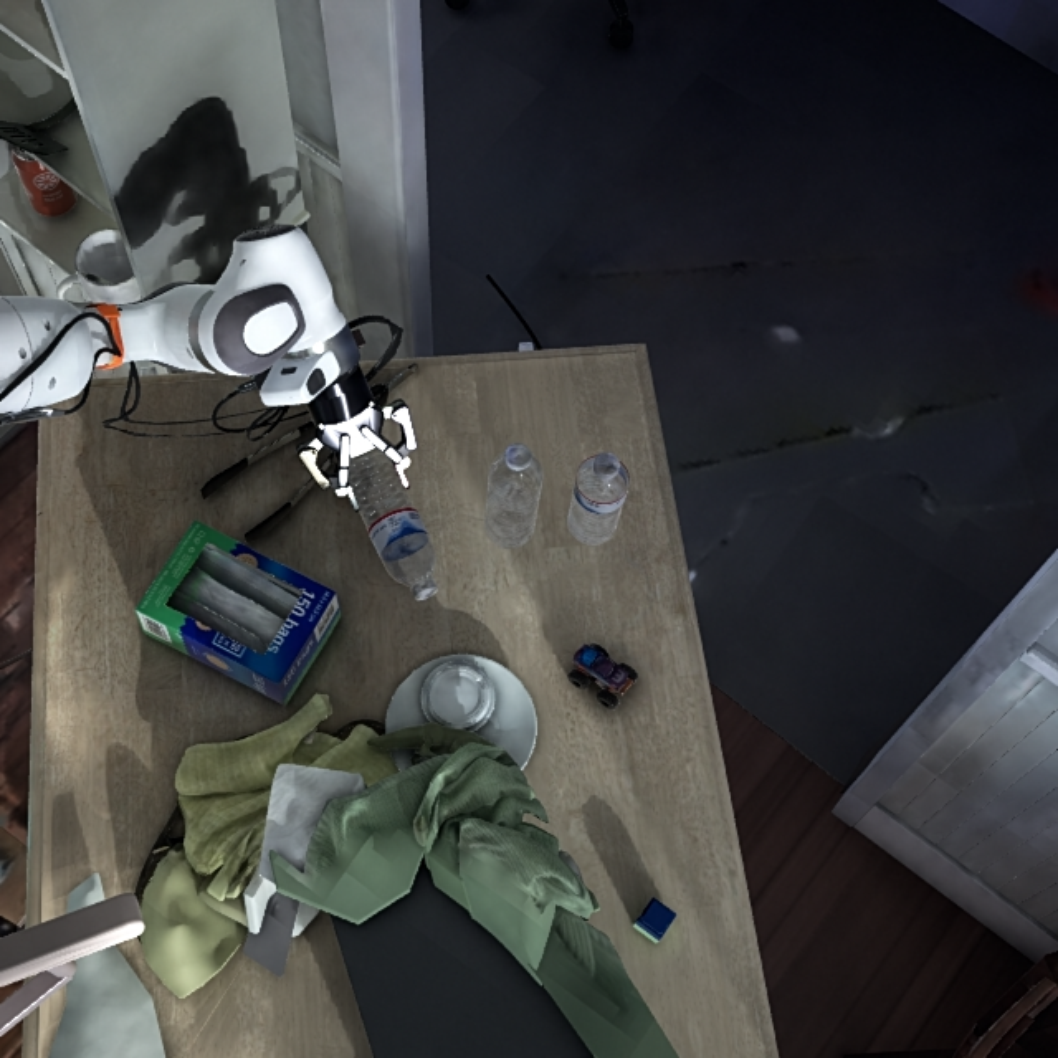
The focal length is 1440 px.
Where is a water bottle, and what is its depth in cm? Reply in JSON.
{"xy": [590, 490], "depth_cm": 167.2}
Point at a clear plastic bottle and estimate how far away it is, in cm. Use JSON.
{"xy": [374, 486], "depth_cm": 170.2}
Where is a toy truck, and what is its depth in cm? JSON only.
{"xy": [620, 678], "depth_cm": 168.4}
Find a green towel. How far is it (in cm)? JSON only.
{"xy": [445, 809], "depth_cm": 142.3}
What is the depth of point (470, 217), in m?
3.098
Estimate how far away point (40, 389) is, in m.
1.362
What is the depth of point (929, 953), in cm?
252.1
